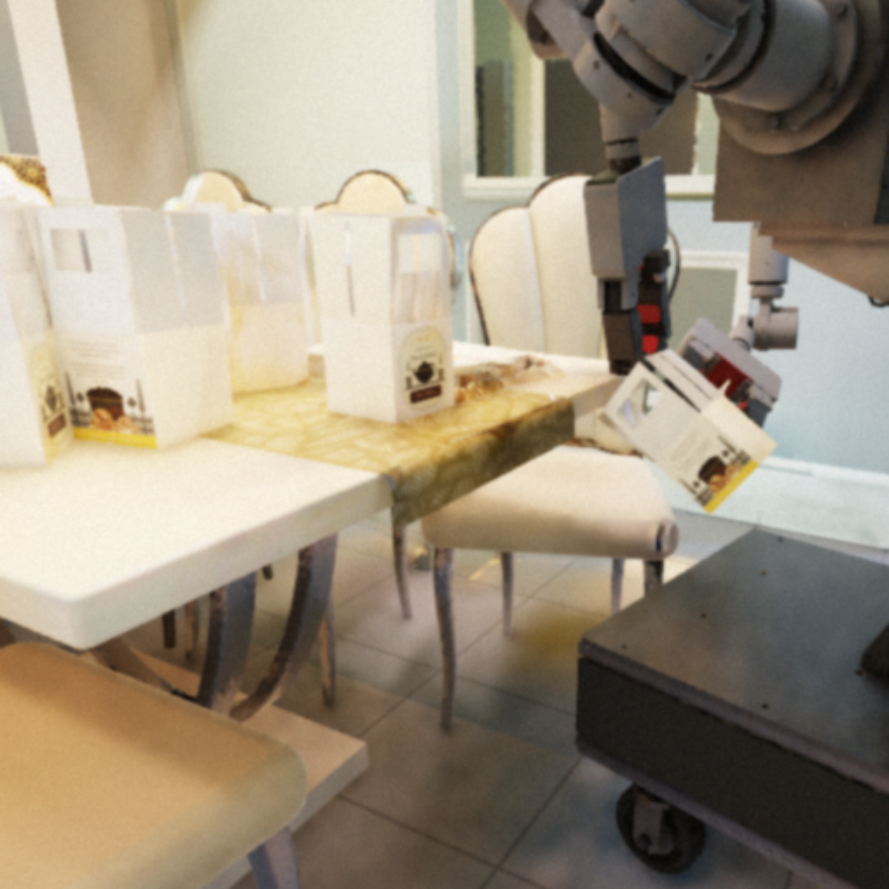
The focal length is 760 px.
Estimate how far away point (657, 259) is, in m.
0.969
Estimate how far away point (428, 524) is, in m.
1.312
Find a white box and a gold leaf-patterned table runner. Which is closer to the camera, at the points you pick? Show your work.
White box: pixel (694, 447), depth ≈ 100.1 cm
Gold leaf-patterned table runner: pixel (488, 447), depth ≈ 77.7 cm
Depths: 77.7 < 100.1
Closer to the camera: gold leaf-patterned table runner
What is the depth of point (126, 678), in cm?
79.9
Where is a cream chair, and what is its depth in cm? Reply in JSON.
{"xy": [124, 781], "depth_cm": 64.8}
